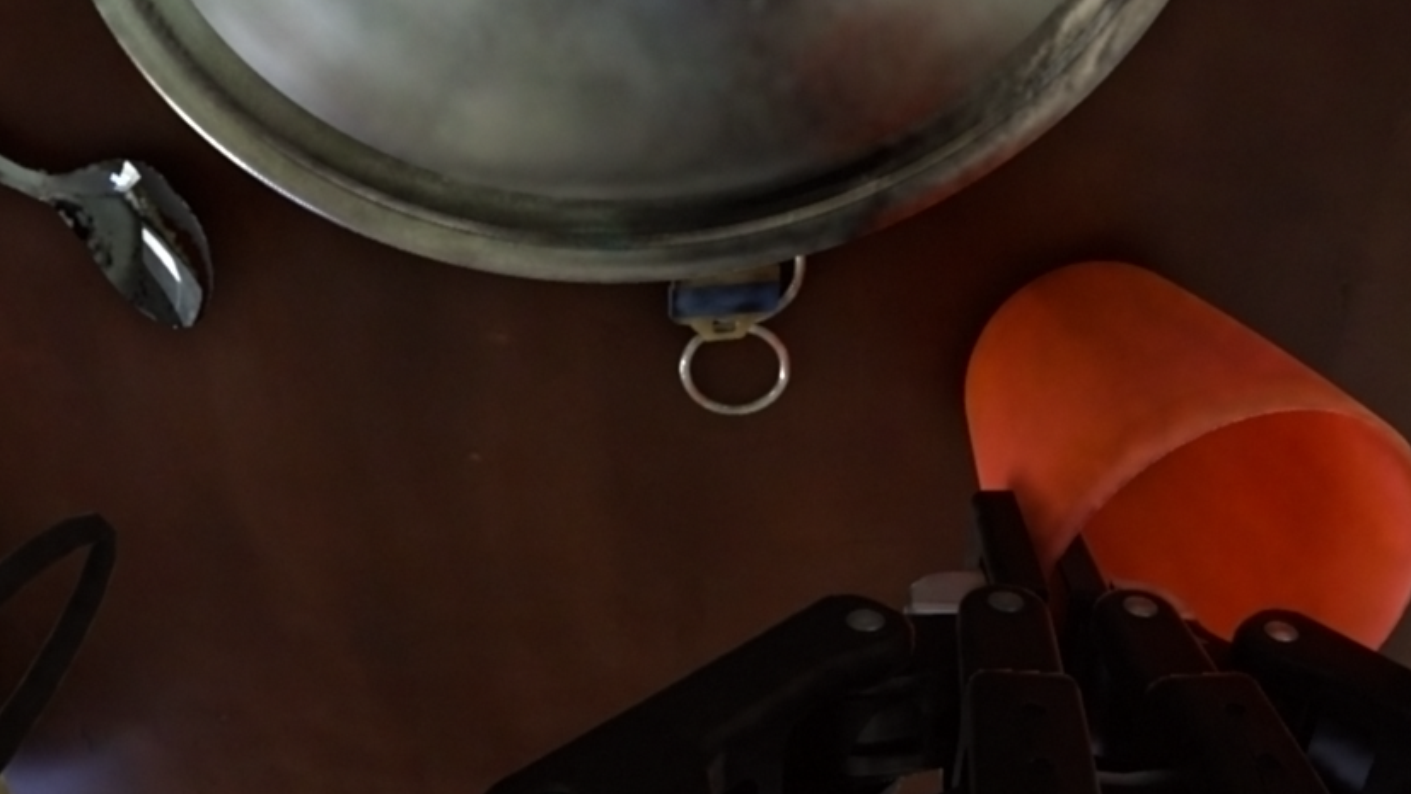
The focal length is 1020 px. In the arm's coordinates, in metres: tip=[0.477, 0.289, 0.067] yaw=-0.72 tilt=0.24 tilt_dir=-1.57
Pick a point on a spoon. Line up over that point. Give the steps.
Spoon: pixel (133, 209)
Where the gripper would land: (1000, 514)
Error right in the picture ≈ -0.170 m
Error up in the picture ≈ 0.050 m
Picture right, in the arm's axes = (cos(yaw), sin(yaw)) = (cos(-0.72), sin(-0.72)) = (0.752, -0.659)
Picture up, in the arm's axes = (-sin(yaw), cos(yaw)) = (0.659, 0.752)
Move = error right * picture right + error up * picture up = -0.170 * (0.752, -0.659) + 0.050 * (0.659, 0.752) = (-0.095, 0.150) m
Target = tip + move = (0.477, 0.289) + (-0.095, 0.150) = (0.382, 0.439) m
Distance to move = sqrt((-0.095)^2 + 0.150^2) = 0.178 m
Already lined up (within 0.02 m)? 0.178 >= 0.02, so no
